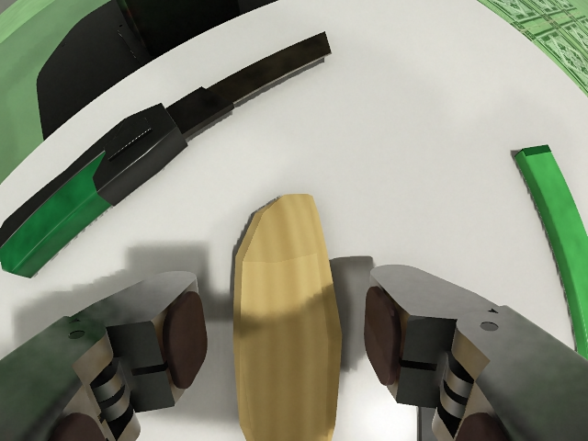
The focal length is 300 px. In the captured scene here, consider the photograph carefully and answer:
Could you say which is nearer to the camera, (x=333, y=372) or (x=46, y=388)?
(x=46, y=388)

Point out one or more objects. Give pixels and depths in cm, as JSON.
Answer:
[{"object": "utility knife", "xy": [94, 186], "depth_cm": 14.2}]

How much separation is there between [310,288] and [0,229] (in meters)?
0.202

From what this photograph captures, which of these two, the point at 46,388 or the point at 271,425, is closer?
the point at 46,388

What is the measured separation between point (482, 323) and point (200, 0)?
0.412 metres

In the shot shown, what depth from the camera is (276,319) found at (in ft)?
0.373

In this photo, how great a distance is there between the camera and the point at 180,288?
10.1 cm

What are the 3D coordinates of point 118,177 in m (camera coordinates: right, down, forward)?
(-0.095, -0.023, 0.144)

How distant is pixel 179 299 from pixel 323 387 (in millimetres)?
64

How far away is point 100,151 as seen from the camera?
0.486 ft

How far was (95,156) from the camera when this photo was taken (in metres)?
0.147

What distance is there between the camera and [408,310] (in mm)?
78

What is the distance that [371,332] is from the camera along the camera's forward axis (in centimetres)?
10.1

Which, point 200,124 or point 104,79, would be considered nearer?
point 200,124

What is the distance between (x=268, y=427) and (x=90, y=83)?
462 mm

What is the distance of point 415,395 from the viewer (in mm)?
77

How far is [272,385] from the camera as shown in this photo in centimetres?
10.5

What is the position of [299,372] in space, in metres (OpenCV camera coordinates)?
(0.002, 0.059, 0.107)
